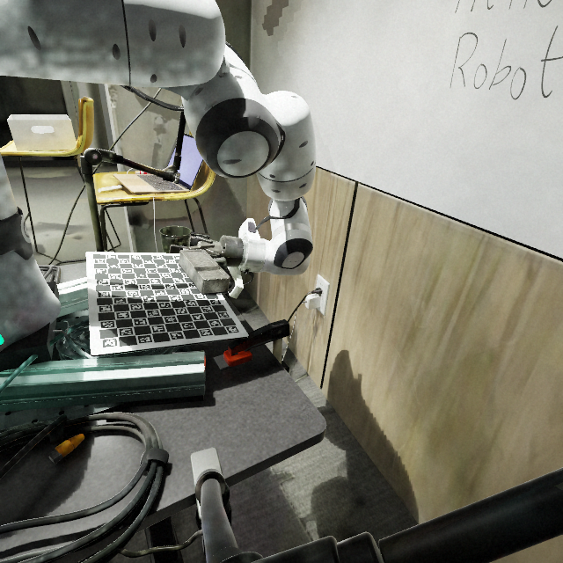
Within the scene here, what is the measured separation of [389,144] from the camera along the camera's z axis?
886mm

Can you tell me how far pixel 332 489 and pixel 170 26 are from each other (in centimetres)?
123.5

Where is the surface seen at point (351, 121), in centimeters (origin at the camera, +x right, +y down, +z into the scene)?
(21.0, -48.0, 100.6)

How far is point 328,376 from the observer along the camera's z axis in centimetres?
137.6

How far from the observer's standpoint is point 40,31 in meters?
0.296

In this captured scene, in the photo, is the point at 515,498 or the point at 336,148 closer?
the point at 515,498

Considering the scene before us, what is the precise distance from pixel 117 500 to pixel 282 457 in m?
0.168

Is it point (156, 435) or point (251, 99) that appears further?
point (251, 99)

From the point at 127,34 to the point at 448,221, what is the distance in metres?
0.697

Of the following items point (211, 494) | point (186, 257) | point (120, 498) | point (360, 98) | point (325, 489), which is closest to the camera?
point (211, 494)

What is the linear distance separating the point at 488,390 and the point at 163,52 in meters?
0.848

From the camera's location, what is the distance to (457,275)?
0.764 metres

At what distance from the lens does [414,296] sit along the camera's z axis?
0.890 meters

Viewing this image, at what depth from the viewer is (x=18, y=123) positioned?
68.86 inches

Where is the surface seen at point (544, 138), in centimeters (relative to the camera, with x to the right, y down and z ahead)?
(45.0, -24.5, 57.2)

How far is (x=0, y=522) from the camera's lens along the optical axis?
29.3 centimetres

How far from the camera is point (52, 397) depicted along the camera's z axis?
0.385 meters
